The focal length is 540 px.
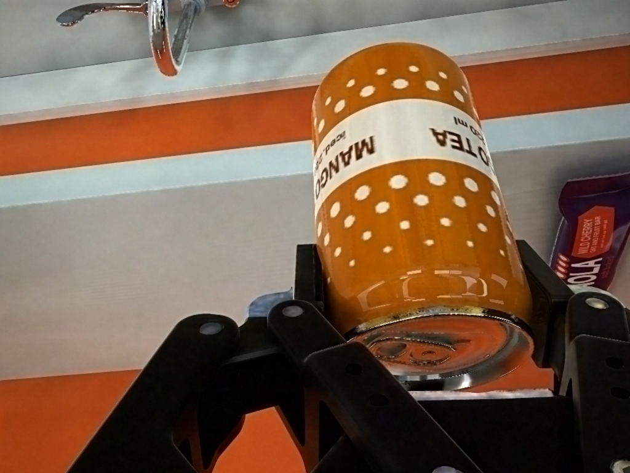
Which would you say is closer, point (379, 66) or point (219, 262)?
point (379, 66)

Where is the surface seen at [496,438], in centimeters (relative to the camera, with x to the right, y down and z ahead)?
(3.0, 3.4, 9.0)

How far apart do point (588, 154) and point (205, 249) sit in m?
0.217

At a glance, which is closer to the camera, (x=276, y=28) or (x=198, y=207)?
(x=198, y=207)

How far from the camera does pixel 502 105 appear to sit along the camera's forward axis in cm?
62.3

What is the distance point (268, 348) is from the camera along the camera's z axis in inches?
4.63

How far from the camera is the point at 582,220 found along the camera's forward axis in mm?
287

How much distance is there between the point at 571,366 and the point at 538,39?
0.674 meters

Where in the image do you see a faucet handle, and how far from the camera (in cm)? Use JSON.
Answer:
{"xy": [85, 11], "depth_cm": 65.2}

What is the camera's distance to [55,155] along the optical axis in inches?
26.59

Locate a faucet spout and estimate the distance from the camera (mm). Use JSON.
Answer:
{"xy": [173, 63], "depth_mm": 537}

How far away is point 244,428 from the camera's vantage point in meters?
0.402

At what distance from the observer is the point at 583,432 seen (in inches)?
3.22

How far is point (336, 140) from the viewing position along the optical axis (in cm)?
16.2

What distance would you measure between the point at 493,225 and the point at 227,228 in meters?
0.199

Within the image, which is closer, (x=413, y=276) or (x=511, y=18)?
(x=413, y=276)

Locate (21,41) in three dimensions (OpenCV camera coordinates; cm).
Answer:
(-41.5, -27.5, 76.1)

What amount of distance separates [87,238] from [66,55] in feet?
1.890

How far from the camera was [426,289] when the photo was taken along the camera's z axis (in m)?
0.123
